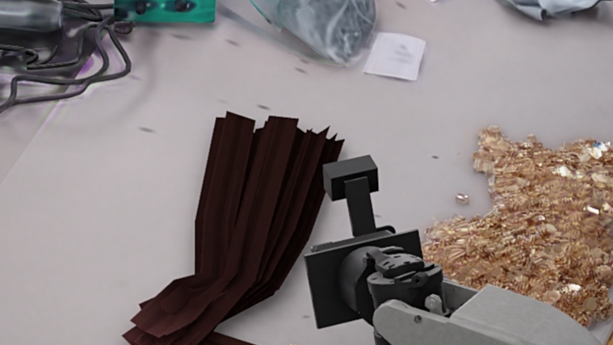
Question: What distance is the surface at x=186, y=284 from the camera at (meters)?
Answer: 2.32 meters.

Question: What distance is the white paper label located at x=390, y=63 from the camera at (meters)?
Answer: 2.60 meters.

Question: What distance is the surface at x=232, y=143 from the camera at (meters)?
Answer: 2.47 meters.

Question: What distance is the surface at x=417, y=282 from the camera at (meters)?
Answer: 2.05 meters.

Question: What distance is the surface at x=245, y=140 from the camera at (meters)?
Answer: 2.48 meters.

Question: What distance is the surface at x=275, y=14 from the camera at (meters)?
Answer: 2.61 meters.

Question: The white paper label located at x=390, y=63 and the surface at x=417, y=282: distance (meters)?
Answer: 0.58 meters.

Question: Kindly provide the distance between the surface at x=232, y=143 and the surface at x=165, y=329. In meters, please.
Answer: 0.26 meters.

